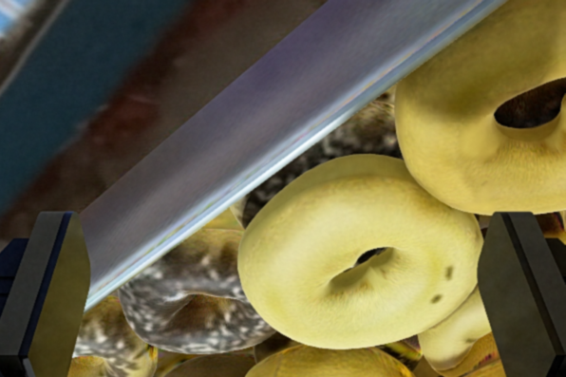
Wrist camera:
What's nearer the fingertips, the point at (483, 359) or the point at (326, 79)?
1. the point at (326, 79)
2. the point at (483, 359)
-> 1
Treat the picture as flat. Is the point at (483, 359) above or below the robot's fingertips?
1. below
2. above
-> 1
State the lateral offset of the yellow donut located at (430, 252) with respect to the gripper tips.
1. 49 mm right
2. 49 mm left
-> 1
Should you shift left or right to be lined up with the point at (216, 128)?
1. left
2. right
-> 1
